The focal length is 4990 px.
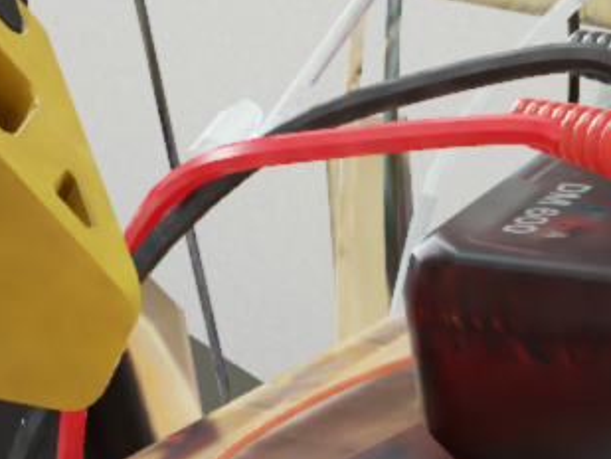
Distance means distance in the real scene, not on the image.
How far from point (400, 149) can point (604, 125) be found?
0.094 feet

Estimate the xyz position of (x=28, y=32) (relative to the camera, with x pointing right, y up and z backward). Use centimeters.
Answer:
(-2.9, 2.0, -51.9)

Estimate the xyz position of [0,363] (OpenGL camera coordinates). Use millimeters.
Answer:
(-31, -14, -511)

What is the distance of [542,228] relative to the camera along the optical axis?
549 mm

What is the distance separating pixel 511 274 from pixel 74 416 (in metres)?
0.123

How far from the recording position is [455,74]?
22.72 inches

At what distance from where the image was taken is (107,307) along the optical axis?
504 millimetres

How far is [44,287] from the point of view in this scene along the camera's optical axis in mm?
505

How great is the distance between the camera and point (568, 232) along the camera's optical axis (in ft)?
1.793

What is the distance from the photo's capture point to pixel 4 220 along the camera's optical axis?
19.83 inches

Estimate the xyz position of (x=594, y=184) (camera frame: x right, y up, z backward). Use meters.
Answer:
(0.032, 0.005, -0.560)

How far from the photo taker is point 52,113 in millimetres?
513

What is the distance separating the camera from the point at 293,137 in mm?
574

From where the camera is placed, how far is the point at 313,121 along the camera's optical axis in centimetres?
59.1
